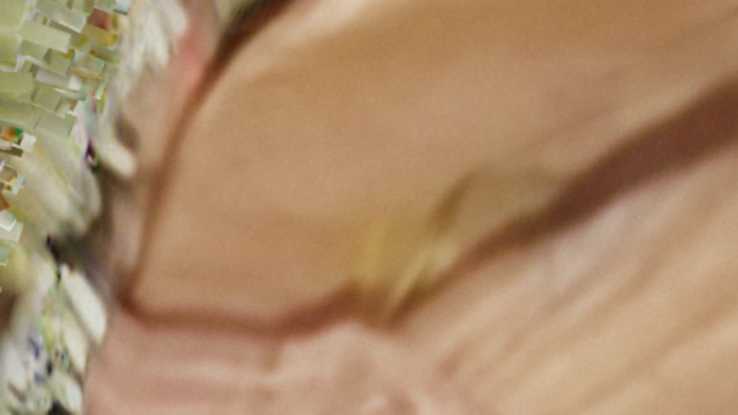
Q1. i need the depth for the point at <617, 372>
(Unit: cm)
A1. 66.7

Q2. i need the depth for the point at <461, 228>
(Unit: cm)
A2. 70.8

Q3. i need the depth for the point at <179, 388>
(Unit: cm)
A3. 67.8

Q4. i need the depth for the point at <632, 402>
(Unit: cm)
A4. 66.8

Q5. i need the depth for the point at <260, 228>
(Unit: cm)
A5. 70.4

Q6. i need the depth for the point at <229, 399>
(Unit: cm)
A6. 67.8

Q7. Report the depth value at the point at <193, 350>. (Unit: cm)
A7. 68.4

